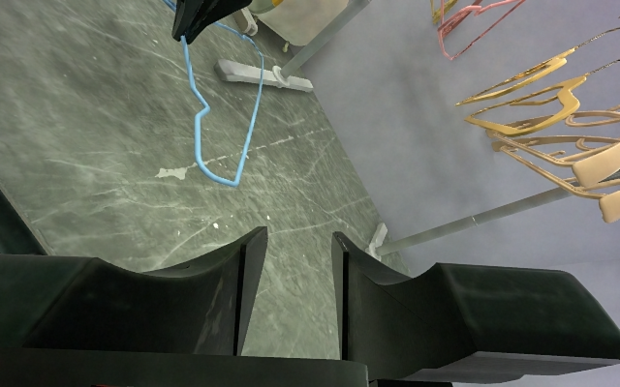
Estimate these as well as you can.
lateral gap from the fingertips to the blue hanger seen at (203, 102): 0.084 m left
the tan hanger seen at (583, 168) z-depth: 0.227 m
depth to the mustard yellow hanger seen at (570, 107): 0.235 m
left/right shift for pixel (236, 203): 0.106 m left
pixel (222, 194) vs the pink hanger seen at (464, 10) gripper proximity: pixel (222, 194)
